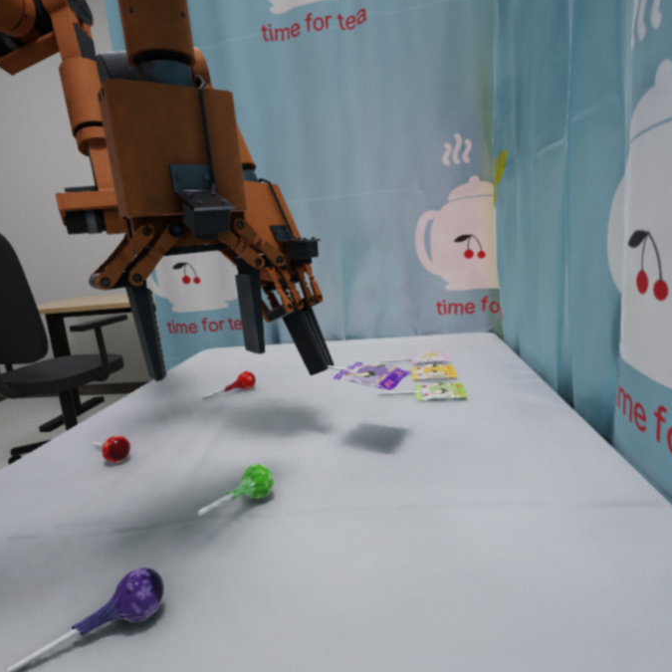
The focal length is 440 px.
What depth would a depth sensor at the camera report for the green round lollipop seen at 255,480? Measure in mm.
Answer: 353 millimeters
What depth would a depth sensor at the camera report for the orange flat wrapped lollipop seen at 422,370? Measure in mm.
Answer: 637 millimeters
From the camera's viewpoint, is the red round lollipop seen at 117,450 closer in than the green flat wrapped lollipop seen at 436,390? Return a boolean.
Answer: True
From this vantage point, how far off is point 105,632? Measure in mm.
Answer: 248 millimeters
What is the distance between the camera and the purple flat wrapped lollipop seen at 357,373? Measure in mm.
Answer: 431 millimeters
